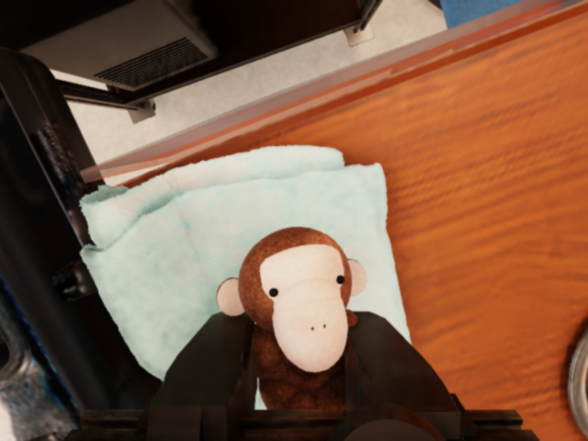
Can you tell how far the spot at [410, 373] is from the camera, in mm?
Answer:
The spot at [410, 373] lies at roughly 91 mm from the camera.
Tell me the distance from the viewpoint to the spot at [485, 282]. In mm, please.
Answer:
The spot at [485, 282] has a depth from the camera of 166 mm.
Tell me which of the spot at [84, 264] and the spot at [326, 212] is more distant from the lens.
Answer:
Looking at the spot at [84, 264] and the spot at [326, 212], the one further back is the spot at [326, 212].
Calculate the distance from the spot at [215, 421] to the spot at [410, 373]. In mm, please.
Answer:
The spot at [410, 373] lies at a distance from the spot at [215, 421] of about 46 mm.
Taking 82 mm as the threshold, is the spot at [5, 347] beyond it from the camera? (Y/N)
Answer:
Y
